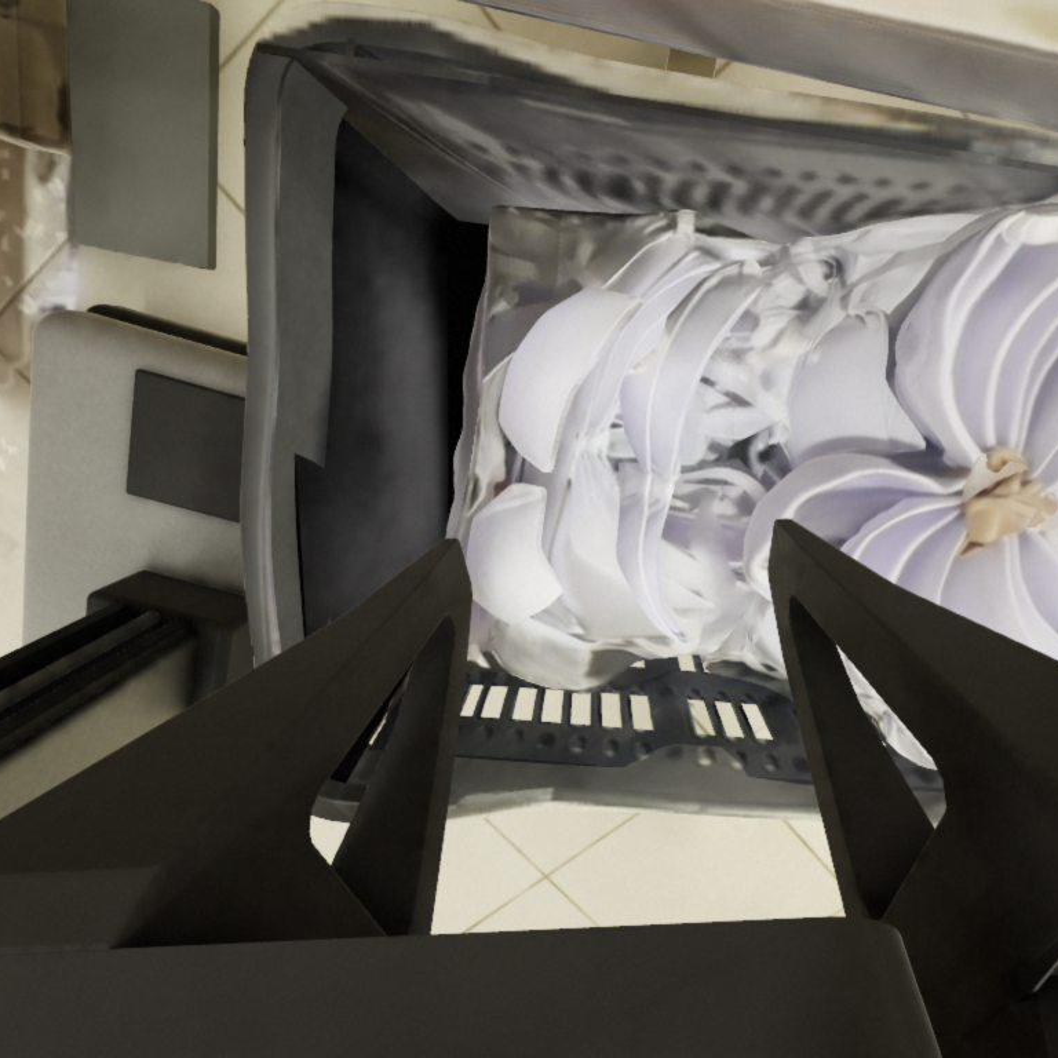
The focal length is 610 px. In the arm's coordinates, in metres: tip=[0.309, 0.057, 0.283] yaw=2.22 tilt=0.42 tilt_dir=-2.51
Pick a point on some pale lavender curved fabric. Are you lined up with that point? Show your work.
Pale lavender curved fabric: at (655, 409)
Spot straight below the gripper: (613, 423)
Offset right in the picture ≈ 0.024 m
Offset up in the picture ≈ 0.009 m
Picture right, in the arm's axes = (cos(yaw), sin(yaw)) = (cos(2.22), sin(2.22)) = (-0.605, 0.797)
Picture up, in the arm's axes = (-sin(yaw), cos(yaw)) = (-0.797, -0.605)
Move = offset right × picture right + offset up × picture up = 0.024 × (-0.605, 0.797) + 0.009 × (-0.797, -0.605) = (-0.022, 0.014) m
Target = tip + move = (0.309, 0.057) + (-0.022, 0.014) = (0.287, 0.071) m
Distance to move = √((-0.022)² + 0.014²) = 0.026 m
Lined up (within 0.02 m)? 0.026 ≥ 0.02, so no
